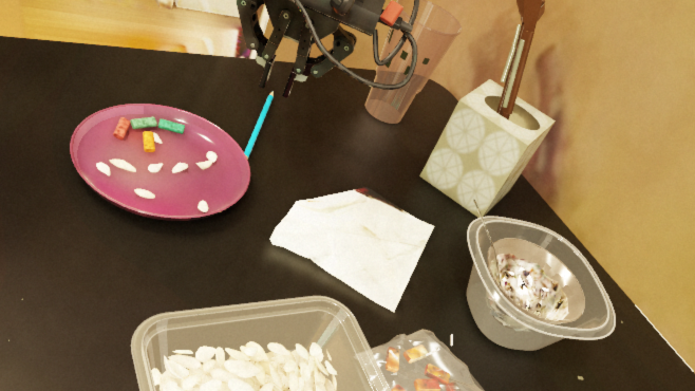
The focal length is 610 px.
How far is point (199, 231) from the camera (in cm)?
63.3
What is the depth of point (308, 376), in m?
0.519
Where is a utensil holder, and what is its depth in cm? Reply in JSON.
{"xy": [469, 152], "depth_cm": 80.8}
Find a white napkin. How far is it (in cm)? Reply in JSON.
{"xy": [334, 241], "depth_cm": 69.0}
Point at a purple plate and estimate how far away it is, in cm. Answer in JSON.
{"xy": [100, 127], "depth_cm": 67.7}
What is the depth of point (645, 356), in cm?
76.1
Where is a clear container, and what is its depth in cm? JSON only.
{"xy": [489, 298], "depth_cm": 64.1}
